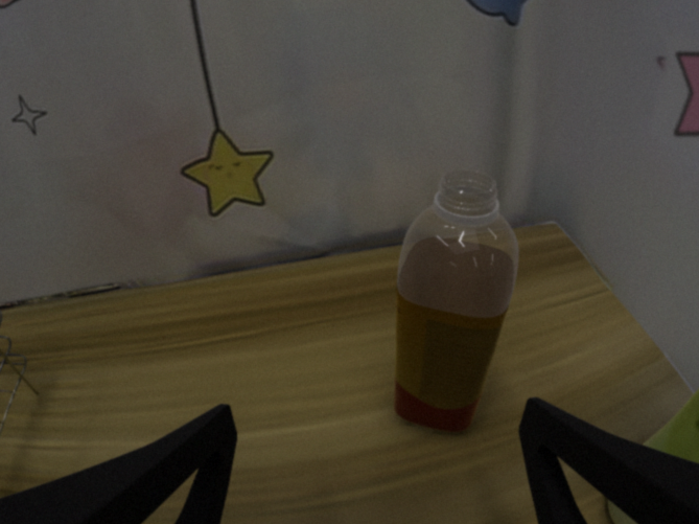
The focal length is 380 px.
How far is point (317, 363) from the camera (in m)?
0.296
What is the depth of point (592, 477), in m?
0.062
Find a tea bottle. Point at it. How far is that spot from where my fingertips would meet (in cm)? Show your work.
Where the fingertips would meet: pixel (378, 425), depth ≈ 10.4 cm
Tea bottle: pixel (441, 371), depth ≈ 19.8 cm
Ahead = object depth - fingertip depth = 19.8 - 10.4 = 9.4 cm
Right of the fingertips ≈ 3.8 cm
Down from the fingertips ≈ 1.3 cm
Total distance = sqrt(ahead^2 + right^2 + down^2) = sqrt(9.4^2 + 3.8^2 + 1.3^2) = 10.2 cm
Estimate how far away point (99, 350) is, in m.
0.307
